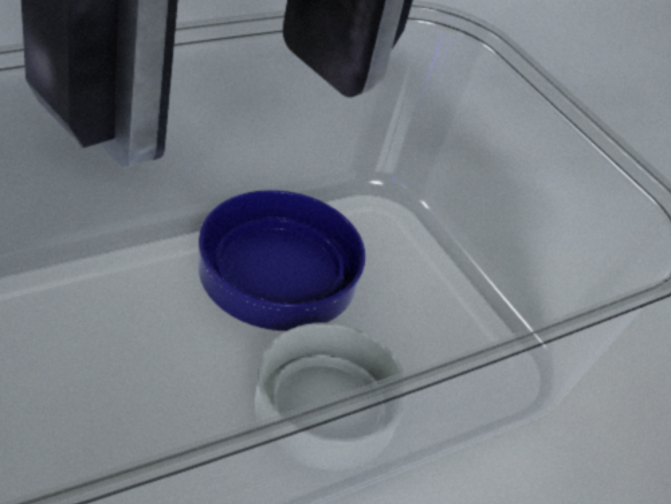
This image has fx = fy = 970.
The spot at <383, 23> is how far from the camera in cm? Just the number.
16.3

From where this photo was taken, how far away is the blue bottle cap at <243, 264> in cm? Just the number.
24.5

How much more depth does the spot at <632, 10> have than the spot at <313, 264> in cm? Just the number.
14.6

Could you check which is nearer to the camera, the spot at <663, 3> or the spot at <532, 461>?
spot at <532, 461>

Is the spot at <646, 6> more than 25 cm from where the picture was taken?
Yes

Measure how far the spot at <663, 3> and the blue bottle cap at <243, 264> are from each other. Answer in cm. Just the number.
25.0

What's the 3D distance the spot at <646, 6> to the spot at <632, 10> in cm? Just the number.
0.9

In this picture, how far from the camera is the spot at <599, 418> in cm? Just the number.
23.3

